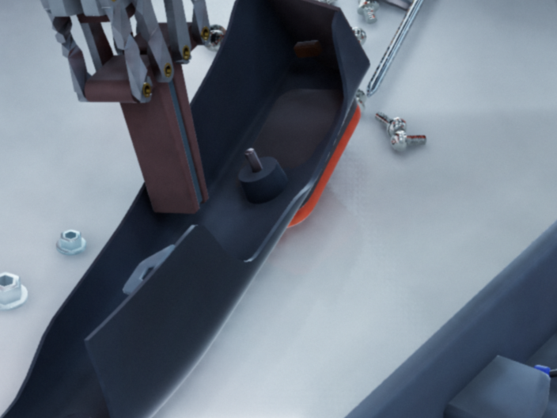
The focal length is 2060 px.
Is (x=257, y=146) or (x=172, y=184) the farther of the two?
(x=257, y=146)

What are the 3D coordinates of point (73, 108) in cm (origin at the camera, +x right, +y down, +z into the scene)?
(-10.0, -4.9, 100.4)

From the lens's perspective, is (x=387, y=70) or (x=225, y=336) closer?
(x=225, y=336)

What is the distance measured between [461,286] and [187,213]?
123 millimetres

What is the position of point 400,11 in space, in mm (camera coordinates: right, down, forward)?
(64, -103, 1081)

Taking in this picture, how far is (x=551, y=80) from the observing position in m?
1.027

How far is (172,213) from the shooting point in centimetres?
90.1

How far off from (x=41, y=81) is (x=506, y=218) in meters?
0.249

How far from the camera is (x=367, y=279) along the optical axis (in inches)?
35.23

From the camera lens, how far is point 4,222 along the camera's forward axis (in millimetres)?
927

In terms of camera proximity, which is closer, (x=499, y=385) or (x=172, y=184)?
(x=499, y=385)

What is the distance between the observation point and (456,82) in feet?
3.362

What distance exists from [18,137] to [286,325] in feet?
0.627

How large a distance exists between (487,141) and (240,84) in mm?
126

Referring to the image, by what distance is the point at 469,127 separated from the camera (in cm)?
99.2

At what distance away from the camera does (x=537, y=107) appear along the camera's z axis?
3.303 feet

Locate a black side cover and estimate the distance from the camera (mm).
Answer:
[274, 119], 951 mm

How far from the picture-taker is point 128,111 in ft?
2.812
